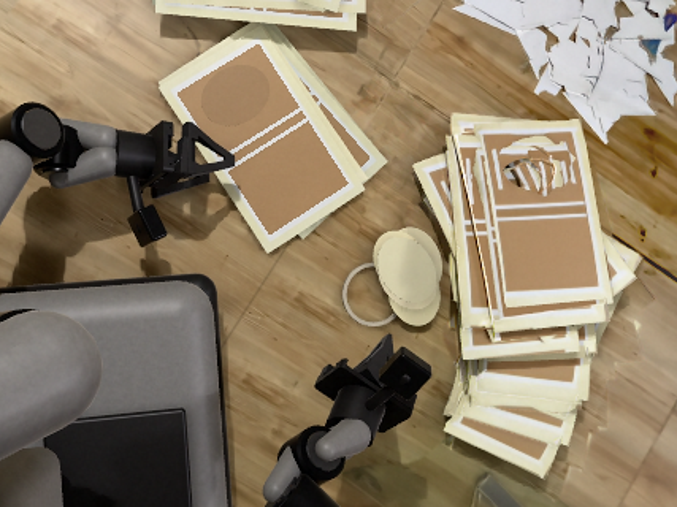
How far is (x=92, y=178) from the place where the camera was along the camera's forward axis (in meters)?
0.960

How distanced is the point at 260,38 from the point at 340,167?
0.664 ft

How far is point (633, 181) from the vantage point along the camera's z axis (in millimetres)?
1196

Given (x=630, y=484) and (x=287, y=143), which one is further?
(x=630, y=484)

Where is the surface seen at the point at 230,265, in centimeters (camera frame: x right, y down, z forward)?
(-14.5, 1.6, 109.5)

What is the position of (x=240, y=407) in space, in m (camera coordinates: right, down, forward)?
(-0.132, 0.207, 1.094)

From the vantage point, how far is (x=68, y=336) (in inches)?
21.25

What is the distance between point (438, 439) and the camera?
44.84 inches

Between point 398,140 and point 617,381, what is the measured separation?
1.556 ft

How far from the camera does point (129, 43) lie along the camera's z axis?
42.45 inches

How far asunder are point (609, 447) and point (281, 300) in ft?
1.722

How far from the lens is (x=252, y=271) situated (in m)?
1.100

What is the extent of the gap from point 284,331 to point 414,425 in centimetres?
22.5

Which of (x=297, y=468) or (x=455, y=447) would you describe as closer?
(x=297, y=468)

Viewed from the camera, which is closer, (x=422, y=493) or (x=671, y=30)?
(x=422, y=493)

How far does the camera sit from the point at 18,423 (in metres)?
0.511

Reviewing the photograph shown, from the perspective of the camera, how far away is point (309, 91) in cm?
111.2
